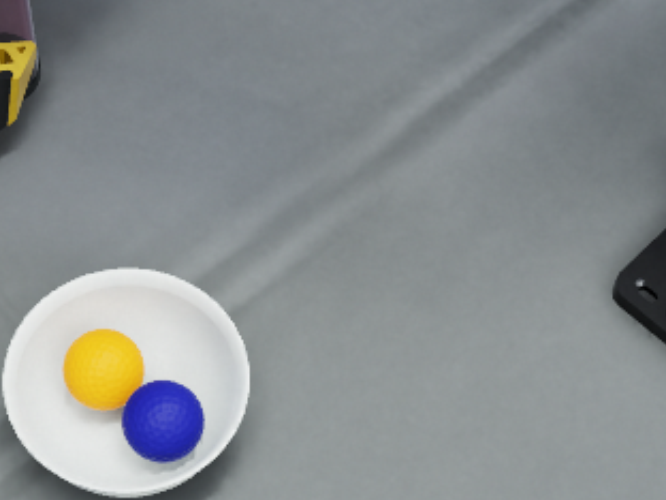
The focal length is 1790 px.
The camera is separated from the orange golf ball near [120, 372] by 823mm.
Measured from the camera, the spot at pixel [178, 300] is 842mm away.
The camera is separated from the blue golf ball near [171, 428] by 810mm.
